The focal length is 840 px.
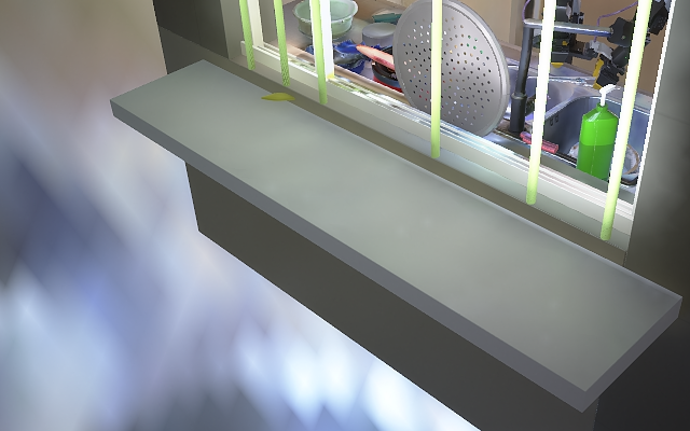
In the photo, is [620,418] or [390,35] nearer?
[620,418]

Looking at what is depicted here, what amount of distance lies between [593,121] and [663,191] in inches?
17.63

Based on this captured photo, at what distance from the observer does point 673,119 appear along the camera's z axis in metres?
1.58

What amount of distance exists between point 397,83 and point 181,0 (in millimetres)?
773

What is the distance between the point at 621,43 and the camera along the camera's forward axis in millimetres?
2333

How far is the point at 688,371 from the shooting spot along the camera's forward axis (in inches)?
72.38

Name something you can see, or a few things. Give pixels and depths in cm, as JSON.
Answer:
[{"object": "black faucet", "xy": [527, 108], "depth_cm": 239.5}, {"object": "carrot", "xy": [384, 56], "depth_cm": 256.8}, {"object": "green dish soap bottle", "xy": [599, 124], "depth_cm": 208.2}]

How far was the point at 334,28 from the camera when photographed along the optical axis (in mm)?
2924

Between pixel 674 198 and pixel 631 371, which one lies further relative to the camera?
pixel 631 371

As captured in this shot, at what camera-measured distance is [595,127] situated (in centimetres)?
208.7

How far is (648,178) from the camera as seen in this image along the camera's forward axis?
5.526ft

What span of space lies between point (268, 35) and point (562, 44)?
93.5 cm

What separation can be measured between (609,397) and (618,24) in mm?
1014

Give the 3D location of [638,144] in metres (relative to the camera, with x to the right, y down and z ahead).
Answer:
(0.882, -0.212, 2.523)

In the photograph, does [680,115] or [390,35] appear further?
[390,35]

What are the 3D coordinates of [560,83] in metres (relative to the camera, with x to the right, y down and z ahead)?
(0.680, -0.417, 2.656)

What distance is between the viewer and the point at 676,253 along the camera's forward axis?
5.637 feet

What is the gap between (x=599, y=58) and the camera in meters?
2.48
